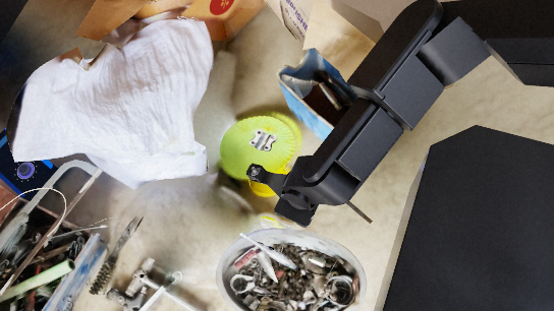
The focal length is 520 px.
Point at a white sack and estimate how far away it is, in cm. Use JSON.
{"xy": [123, 128], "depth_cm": 95.4}
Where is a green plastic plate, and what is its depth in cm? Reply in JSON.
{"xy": [240, 157], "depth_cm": 120.3}
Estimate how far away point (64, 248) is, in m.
1.09
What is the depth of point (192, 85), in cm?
104.1
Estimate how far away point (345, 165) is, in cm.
76.4
